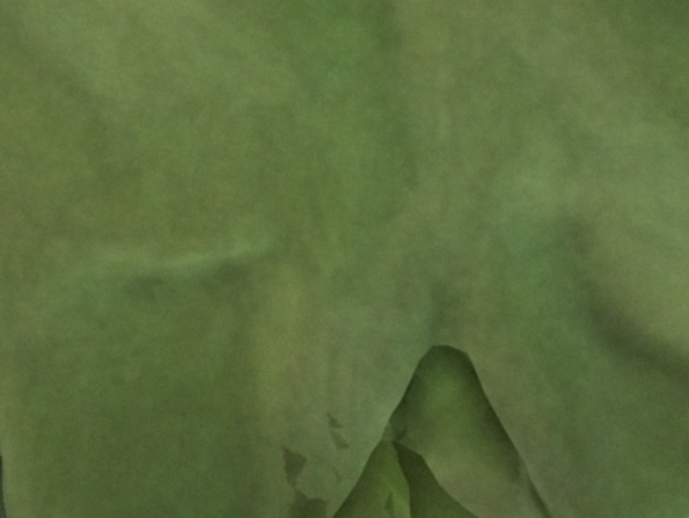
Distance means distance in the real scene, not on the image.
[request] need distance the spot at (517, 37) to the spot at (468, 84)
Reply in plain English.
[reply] About 0.3 inches apart.
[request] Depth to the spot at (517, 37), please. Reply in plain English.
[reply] It's about 5.7 inches away.
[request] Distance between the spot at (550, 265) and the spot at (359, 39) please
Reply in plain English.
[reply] 1.3 inches or so.
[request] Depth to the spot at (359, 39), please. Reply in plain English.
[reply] Maybe 6.0 inches.
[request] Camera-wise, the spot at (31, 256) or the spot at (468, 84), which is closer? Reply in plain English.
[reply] The spot at (468, 84).
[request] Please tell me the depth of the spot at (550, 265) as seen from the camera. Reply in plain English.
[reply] The camera is 6.5 inches from the spot at (550, 265).
